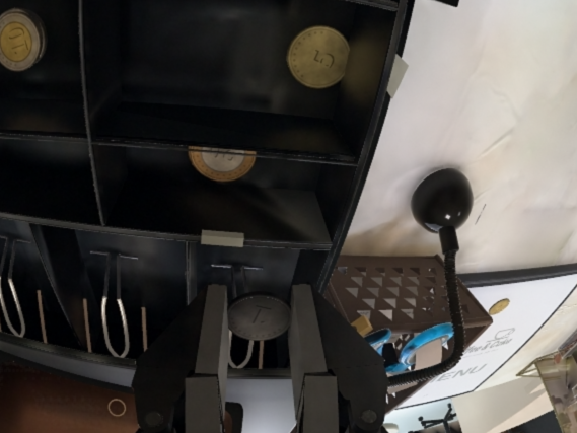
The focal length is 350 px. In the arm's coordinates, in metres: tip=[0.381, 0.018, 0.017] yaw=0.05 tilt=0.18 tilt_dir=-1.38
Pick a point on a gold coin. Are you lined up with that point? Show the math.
Gold coin: at (320, 57)
Going straight down, the gripper lands at: (253, 197)
Offset right in the image ≈ 0.028 m
Offset up in the image ≈ 0.071 m
Image right, in the arm's axes = (cos(yaw), sin(yaw)) = (cos(0.05), sin(0.05)) = (0.999, 0.050)
Image up, in the arm's axes = (-sin(yaw), cos(yaw)) = (-0.050, 0.999)
Move = offset right · image right + offset up · image up = 0.028 · (0.999, 0.050) + 0.071 · (-0.050, 0.999) = (0.024, 0.072) m
Target = tip + move = (0.381, 0.018) + (0.024, 0.072) = (0.405, 0.090) m
Length of the move = √(0.024² + 0.072²) = 0.076 m
Lined up (within 0.02 m)? 0.076 ≥ 0.02, so no
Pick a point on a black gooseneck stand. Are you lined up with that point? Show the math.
Black gooseneck stand: at (452, 205)
Going straight down, the gripper lands at: (253, 197)
Offset right in the image ≈ 0.123 m
Offset up in the image ≈ -0.017 m
Image right, in the arm's axes = (cos(yaw), sin(yaw)) = (cos(0.05), sin(0.05)) = (0.999, 0.050)
Image up, in the arm's axes = (-sin(yaw), cos(yaw)) = (-0.050, 0.999)
Move = offset right · image right + offset up · image up = 0.123 · (0.999, 0.050) + (-0.017) · (-0.050, 0.999) = (0.124, -0.011) m
Target = tip + move = (0.381, 0.018) + (0.124, -0.011) = (0.505, 0.007) m
Length of the move = √(0.124² + (-0.011)²) = 0.124 m
Lined up (within 0.02 m)? 0.124 ≥ 0.02, so no
